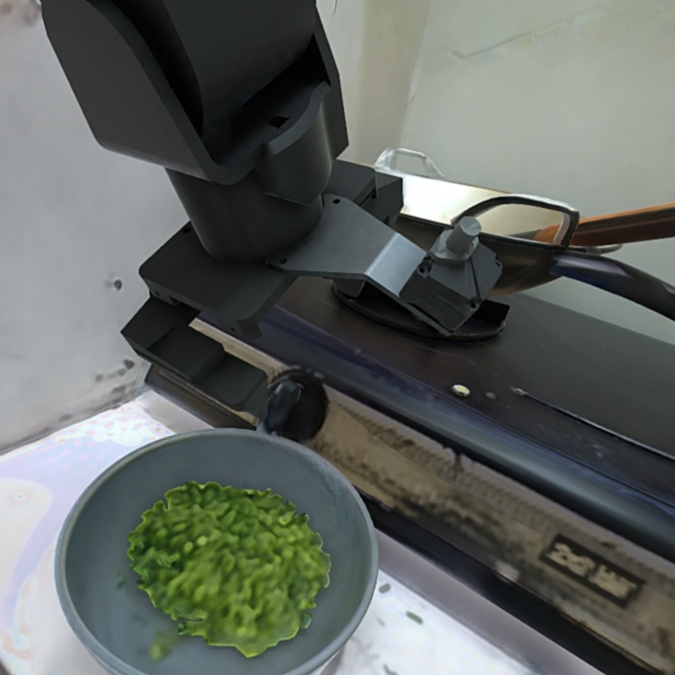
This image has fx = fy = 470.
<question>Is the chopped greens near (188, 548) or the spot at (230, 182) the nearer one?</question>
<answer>spot at (230, 182)</answer>
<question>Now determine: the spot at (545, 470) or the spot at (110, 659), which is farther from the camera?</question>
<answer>spot at (545, 470)</answer>
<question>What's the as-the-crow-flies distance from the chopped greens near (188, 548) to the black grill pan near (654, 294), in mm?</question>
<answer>325</answer>
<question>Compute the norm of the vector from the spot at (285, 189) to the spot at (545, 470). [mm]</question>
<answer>225</answer>
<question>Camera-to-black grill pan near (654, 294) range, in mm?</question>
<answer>297</answer>
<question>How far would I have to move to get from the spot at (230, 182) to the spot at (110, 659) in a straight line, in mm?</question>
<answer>183</answer>
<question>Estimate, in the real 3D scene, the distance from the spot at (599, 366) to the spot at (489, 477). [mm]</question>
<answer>202</answer>
